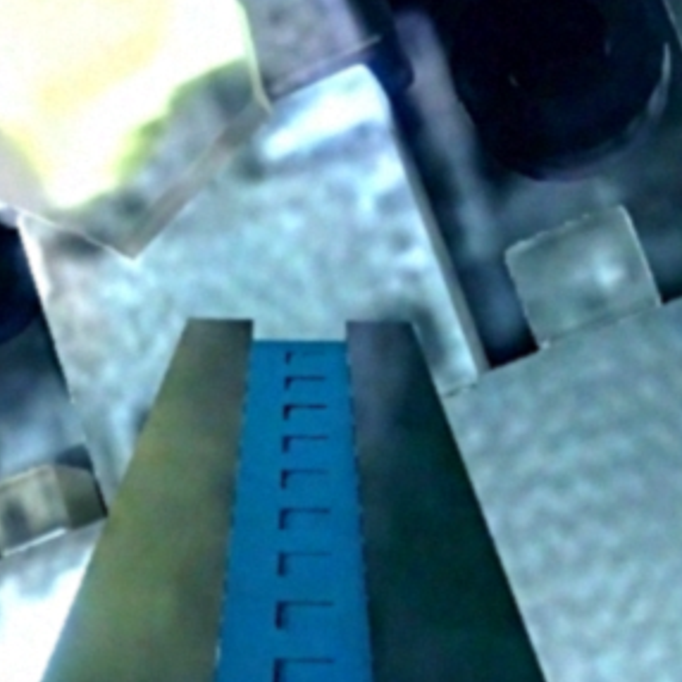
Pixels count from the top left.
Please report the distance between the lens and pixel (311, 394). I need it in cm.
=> 7.4 centimeters
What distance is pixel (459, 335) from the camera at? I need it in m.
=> 0.124 meters
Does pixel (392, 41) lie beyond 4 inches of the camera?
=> yes
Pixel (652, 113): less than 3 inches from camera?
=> no
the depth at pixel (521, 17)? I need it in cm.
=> 12.9 centimeters
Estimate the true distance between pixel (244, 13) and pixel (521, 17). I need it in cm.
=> 2.3 centimeters
